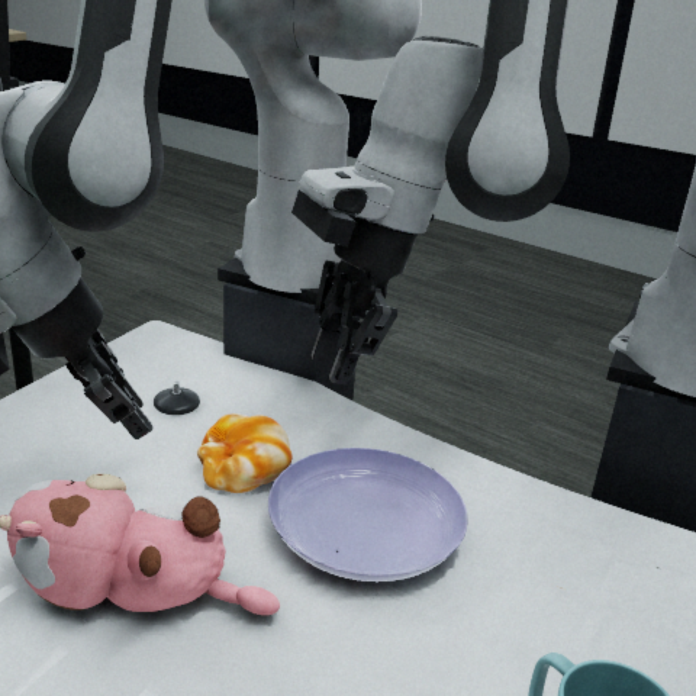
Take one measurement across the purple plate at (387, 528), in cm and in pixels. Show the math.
Real size: about 19.5 cm
Edge pixels: (270, 514), (466, 514)
Size in pixels = 466 - 270 = 196 px
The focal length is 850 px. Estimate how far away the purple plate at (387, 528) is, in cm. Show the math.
Depth = focal length * real size / size in pixels = 850 * 19.5 / 196 = 84.6 cm
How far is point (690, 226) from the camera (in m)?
0.853
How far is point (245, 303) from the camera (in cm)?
110.7
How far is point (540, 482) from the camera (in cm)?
93.4
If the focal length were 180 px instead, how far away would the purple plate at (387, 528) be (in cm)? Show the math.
Depth = focal length * real size / size in pixels = 180 * 19.5 / 196 = 17.9 cm
